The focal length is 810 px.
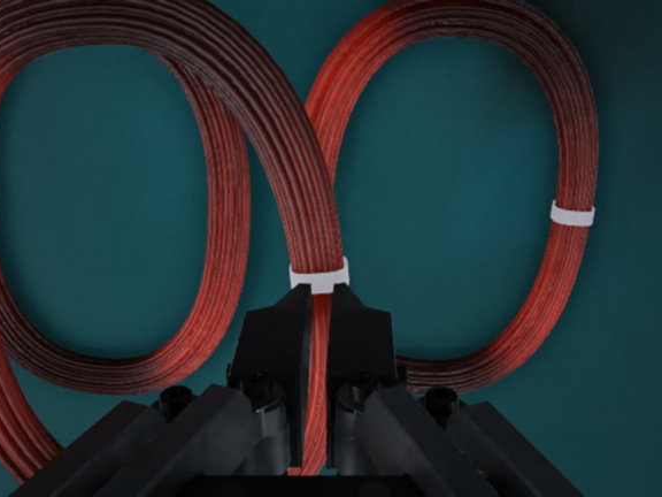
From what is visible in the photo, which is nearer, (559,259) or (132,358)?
(559,259)

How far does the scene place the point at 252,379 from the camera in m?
0.136

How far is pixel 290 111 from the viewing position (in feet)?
0.591

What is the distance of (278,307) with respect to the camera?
17.1 cm

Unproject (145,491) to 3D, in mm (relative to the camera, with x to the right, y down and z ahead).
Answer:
(-24, 31, 104)

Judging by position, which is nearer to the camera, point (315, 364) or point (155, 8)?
point (155, 8)

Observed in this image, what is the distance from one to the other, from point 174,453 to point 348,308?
6.7 centimetres

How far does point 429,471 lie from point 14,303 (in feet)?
0.763

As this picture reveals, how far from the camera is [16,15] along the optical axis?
6.89 inches

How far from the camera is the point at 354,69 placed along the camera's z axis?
260 millimetres

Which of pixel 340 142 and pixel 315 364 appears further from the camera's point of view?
pixel 340 142

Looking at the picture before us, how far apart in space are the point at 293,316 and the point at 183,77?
0.415 feet

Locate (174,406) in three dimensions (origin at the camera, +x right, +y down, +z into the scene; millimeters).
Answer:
(-25, 25, 129)

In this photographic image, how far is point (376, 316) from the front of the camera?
0.165m

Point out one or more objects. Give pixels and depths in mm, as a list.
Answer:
- red wire coil (571, 128): 266 mm

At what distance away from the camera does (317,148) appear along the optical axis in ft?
0.607

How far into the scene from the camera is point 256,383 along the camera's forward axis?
133mm

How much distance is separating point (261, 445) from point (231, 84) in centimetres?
8.1
